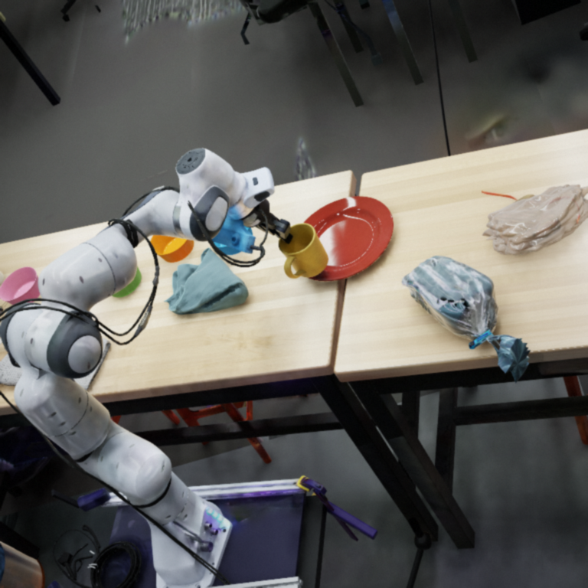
Measured in 3D, the distance from the yellow mug at (311, 248) to pixel (540, 339) is 0.53 m.
From the lens, the teal towel at (188, 290) is about 2.22 m away.
The segment joining the bread bag at (449, 280) and pixel (96, 526) has a length of 1.89 m.
